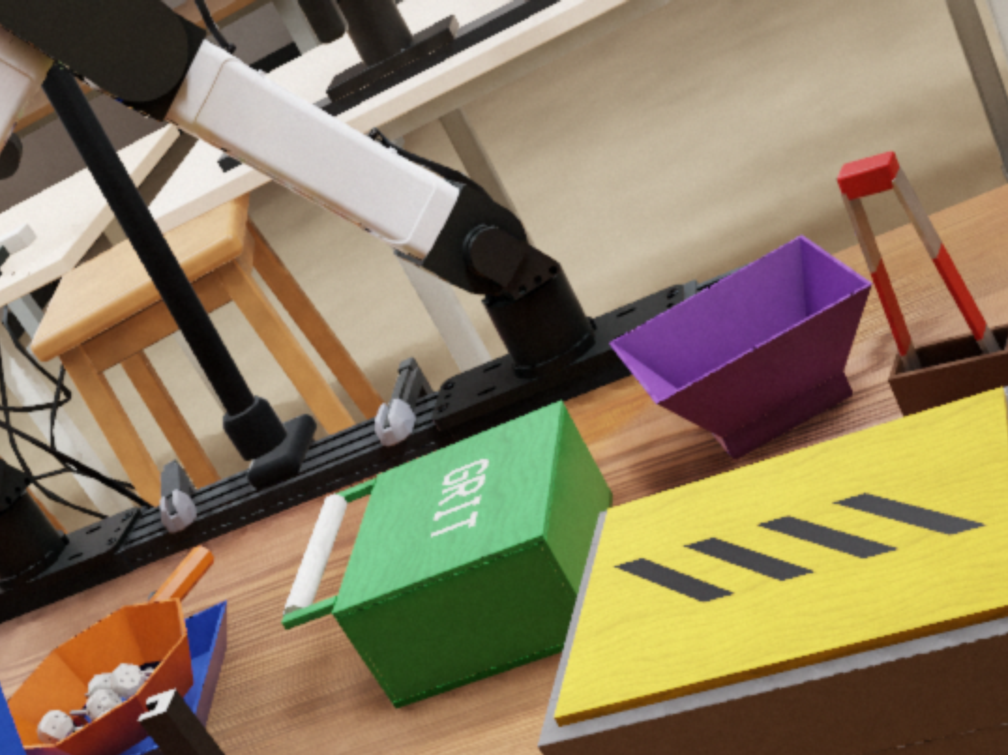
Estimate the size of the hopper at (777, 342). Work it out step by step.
Actual size ~ 13.1 cm
Edge pixels: (663, 407), (869, 291)
Size in the image = sqrt((869 - 663)**2 + (407 - 291)**2) = 236 px
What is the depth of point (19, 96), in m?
0.929
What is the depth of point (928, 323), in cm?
94.8
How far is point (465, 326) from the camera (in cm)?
232.8
